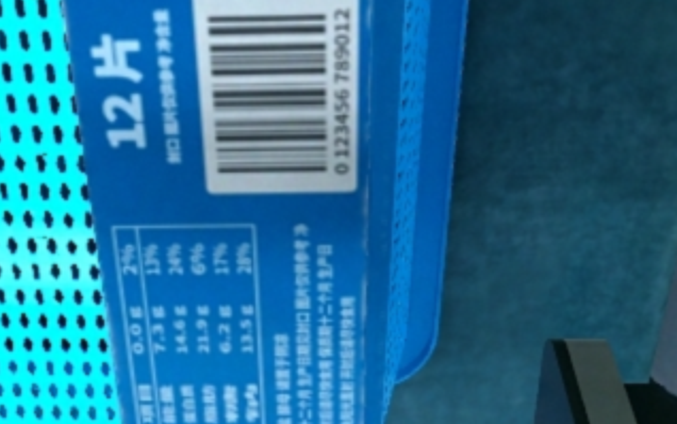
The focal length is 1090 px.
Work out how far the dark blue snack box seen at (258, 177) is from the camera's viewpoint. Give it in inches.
7.2 inches
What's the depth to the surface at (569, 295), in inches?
21.8 inches
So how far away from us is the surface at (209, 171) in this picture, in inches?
7.1 inches
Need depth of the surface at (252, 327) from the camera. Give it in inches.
7.8 inches
